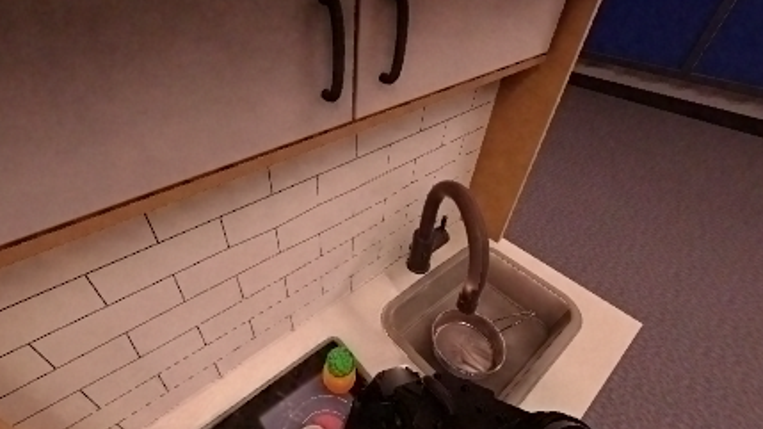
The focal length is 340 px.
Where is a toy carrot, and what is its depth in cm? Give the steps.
Location: (344, 364)
Edges: (339, 347), (339, 392)
Span in pixels = 392 - 347 = 45 px
Actual span: about 5.0 cm
Distance = focal length * actual span / span in pixels = 340 * 5.0 / 45 = 37.8 cm
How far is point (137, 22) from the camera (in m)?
0.150
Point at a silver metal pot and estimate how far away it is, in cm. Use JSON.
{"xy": [459, 349], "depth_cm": 48.9}
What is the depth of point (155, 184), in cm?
19.1
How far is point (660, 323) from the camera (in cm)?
116.4
